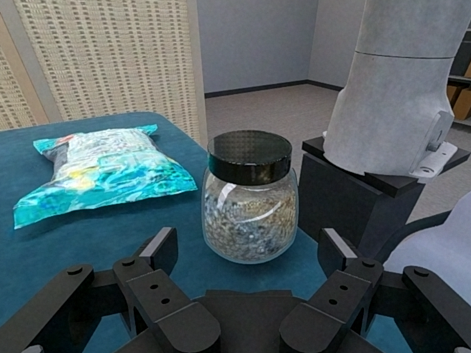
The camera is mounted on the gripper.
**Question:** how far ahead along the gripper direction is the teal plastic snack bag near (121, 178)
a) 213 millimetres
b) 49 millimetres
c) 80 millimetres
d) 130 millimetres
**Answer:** d

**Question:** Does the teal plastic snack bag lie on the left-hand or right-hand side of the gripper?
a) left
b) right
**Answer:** a

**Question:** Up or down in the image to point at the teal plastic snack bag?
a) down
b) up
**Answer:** b

